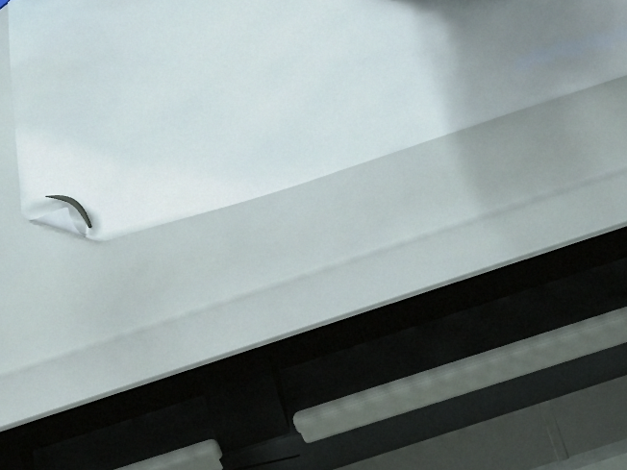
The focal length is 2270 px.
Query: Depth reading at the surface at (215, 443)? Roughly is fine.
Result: The surface at (215, 443) appears at a camera distance of 36 centimeters.
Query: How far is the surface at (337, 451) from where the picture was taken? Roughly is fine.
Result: From the lens, the surface at (337, 451) is about 36 centimeters away.
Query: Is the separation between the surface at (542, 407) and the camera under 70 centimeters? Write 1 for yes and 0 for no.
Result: 1
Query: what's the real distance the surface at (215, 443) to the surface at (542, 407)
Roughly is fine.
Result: Measured in 3D, the distance from the surface at (215, 443) to the surface at (542, 407) is 6 centimeters.
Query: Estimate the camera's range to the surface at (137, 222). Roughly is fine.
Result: The surface at (137, 222) lies at roughly 37 centimeters from the camera.
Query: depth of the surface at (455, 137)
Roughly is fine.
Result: Looking through the camera, the surface at (455, 137) is about 36 centimeters away.
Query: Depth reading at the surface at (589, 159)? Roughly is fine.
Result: The estimated depth of the surface at (589, 159) from the camera is 34 centimeters.
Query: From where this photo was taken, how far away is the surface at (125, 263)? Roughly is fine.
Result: Along the camera's viewing axis, the surface at (125, 263) is 36 centimeters out.
